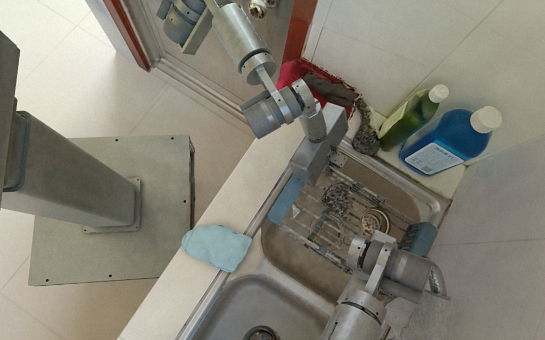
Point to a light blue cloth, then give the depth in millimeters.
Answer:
[215, 245], 806 millimeters

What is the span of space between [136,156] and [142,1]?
638 mm

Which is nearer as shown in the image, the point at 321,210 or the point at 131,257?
the point at 321,210

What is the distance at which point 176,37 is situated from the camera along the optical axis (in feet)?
2.451

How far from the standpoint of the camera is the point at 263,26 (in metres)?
1.077

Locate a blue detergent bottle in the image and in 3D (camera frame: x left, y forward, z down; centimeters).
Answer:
[448,134], at (-36.1, 71.6, -7.3)

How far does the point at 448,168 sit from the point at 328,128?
32.3 centimetres

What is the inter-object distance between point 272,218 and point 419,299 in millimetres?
364

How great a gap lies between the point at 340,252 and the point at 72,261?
888 mm

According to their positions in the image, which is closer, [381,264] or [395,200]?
[381,264]

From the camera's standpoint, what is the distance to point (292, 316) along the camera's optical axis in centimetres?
97.8

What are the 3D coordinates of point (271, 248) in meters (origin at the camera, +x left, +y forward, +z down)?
(0.002, 1.016, 0.230)

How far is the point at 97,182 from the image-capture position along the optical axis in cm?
91.7

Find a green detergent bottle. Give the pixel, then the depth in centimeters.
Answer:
(407, 120), 75.5 centimeters

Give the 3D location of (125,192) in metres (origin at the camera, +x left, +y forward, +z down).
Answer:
(0.478, 1.133, 0.072)

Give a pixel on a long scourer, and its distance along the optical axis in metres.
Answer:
(370, 141), 0.896 metres

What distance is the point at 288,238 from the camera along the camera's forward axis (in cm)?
103.3

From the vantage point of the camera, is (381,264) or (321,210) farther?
(321,210)

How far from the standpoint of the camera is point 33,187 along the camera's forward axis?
0.633 meters

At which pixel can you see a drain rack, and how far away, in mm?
(289, 191), 801 mm

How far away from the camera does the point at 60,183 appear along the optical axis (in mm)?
728

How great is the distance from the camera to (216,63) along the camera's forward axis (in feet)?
4.894

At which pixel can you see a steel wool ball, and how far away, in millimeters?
(342, 201), 862 millimeters
